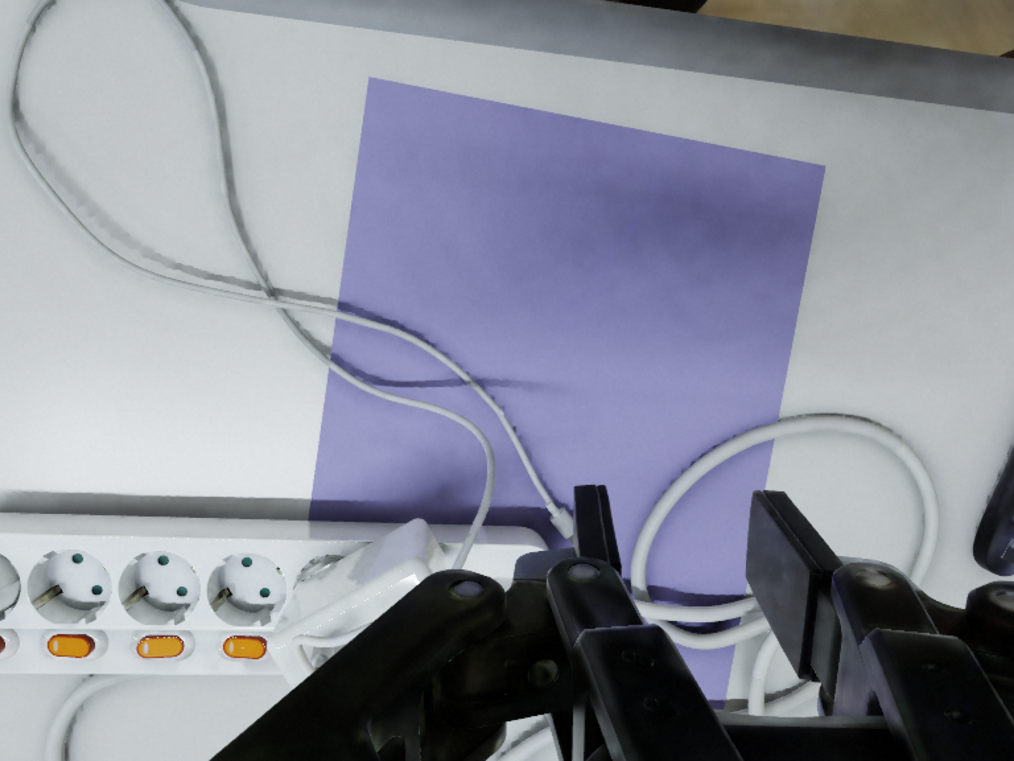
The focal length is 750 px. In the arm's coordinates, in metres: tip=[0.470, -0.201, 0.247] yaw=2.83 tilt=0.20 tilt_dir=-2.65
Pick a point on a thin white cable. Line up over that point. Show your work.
Thin white cable: at (560, 514)
Going straight down, the gripper lands at: (529, 393)
Gap right in the image ≈ 0.017 m
Gap up in the image ≈ -0.068 m
Image right, in the arm's axes = (cos(yaw), sin(yaw)) = (cos(2.83), sin(2.83)) = (-0.952, 0.307)
Image up, in the arm's axes = (-sin(yaw), cos(yaw)) = (-0.307, -0.952)
Move = gap right × image right + gap up × image up = 0.017 × (-0.952, 0.307) + (-0.068) × (-0.307, -0.952) = (0.005, 0.070) m
Target = tip + move = (0.470, -0.201) + (0.005, 0.070) = (0.475, -0.131) m
Length of the move = √(0.005² + 0.070²) = 0.070 m
Lined up to begin with (within 0.02 m)? 0.070 ≥ 0.02, so no
